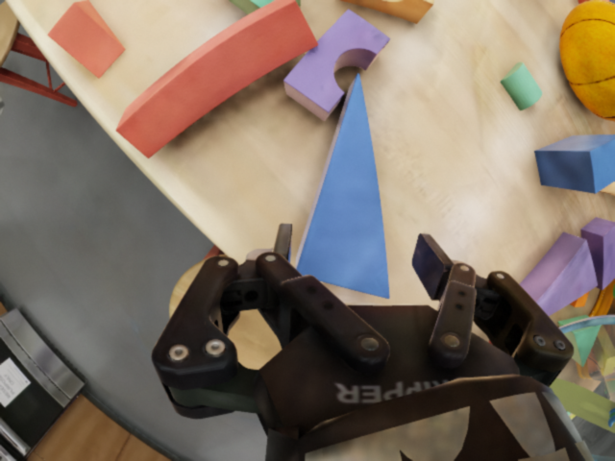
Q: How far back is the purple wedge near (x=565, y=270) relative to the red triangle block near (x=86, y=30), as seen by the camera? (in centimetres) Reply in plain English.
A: About 4.9 centimeters further away.
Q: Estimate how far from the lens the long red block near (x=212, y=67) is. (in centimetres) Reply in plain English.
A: It's about 16.0 centimeters away.
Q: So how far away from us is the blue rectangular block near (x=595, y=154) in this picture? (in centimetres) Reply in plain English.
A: Its depth is about 15.0 centimeters.
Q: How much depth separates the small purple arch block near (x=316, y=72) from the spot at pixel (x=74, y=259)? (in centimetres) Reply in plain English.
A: Estimated 109.3 centimeters.
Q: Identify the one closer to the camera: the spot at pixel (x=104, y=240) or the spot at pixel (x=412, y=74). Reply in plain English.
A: That would be the spot at pixel (x=412, y=74).
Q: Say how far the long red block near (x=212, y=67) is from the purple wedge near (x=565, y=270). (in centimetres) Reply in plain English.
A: I get 35.3 centimeters.
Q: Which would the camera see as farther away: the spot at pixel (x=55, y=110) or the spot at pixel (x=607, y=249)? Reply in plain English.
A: The spot at pixel (x=55, y=110) is further away.
